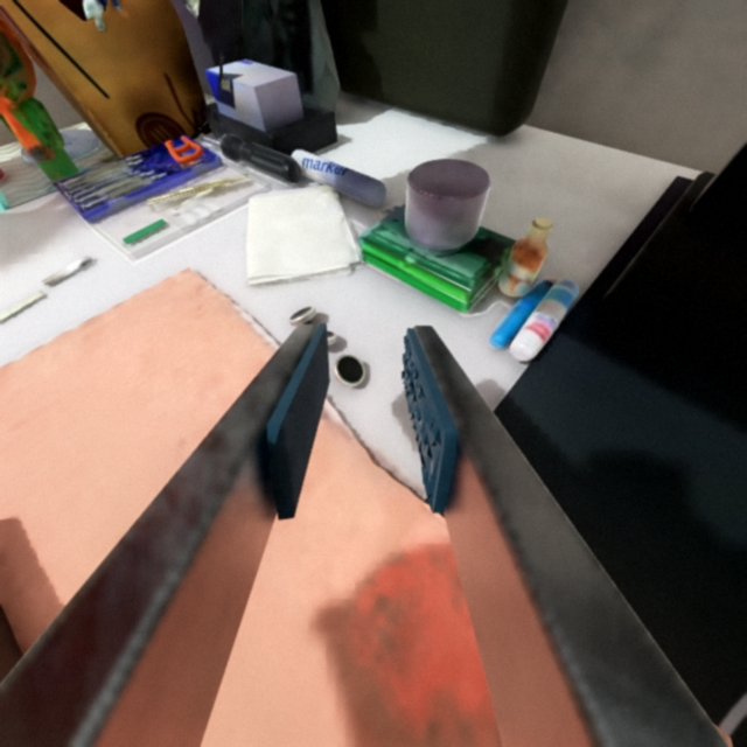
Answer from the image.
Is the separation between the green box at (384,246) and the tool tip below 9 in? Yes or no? Yes
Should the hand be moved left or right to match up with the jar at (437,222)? Right
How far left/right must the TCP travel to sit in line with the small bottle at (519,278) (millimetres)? 85 mm to the right
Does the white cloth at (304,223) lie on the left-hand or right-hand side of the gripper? Left
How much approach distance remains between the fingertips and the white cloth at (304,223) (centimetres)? 15.8 cm
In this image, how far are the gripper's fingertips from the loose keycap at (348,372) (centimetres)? 5.0 cm
